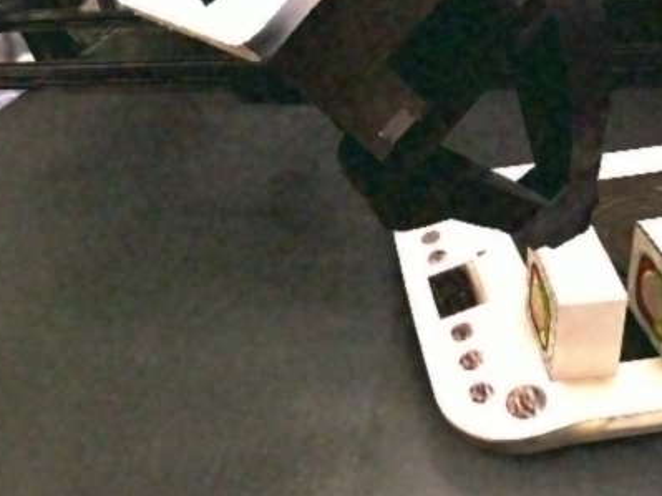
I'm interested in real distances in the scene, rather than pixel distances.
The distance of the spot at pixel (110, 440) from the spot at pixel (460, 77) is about 8.9 in.
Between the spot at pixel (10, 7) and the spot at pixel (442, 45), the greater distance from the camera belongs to the spot at pixel (10, 7).
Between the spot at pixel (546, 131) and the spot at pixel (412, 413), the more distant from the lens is the spot at pixel (412, 413).
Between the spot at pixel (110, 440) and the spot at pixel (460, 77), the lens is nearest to the spot at pixel (460, 77).
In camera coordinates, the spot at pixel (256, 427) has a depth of 10.7 in.
